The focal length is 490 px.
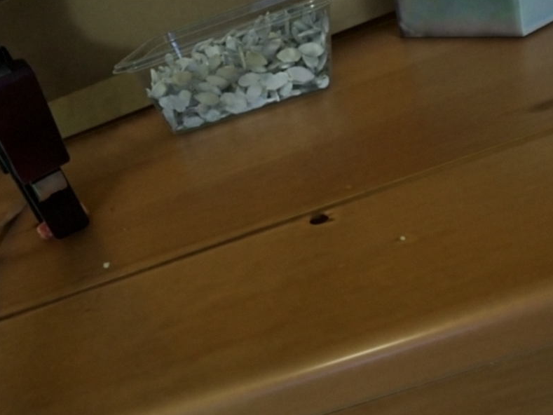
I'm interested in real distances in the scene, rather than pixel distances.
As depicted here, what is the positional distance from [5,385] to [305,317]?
0.12 m

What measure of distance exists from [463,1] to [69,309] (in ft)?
1.08

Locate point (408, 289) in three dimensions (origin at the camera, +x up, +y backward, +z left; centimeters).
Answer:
(-2.6, -16.6, -4.2)

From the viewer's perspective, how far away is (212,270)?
20.7 cm

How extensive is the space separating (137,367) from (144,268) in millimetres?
64

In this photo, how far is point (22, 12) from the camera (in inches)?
17.31

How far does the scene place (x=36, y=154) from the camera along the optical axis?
0.749ft

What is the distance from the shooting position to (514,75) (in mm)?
289

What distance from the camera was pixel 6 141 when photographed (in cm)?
21.4

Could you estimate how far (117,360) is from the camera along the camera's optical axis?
0.573ft

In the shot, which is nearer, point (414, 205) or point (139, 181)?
point (414, 205)

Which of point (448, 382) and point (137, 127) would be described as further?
point (137, 127)

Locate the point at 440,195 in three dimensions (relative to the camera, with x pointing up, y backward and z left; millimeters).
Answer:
(5, -207, -65)

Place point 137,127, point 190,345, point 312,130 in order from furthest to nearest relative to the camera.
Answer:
point 137,127, point 312,130, point 190,345

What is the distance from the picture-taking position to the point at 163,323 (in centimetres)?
18.6

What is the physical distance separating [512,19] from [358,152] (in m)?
0.16

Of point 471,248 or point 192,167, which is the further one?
point 192,167

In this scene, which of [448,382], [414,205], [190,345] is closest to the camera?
[190,345]

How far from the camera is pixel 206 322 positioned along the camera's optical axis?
0.18 meters

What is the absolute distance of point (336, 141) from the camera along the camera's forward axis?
0.931 feet

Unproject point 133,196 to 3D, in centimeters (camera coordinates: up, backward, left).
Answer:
(0.7, -30.5, 9.2)

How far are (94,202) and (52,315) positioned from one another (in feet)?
0.39
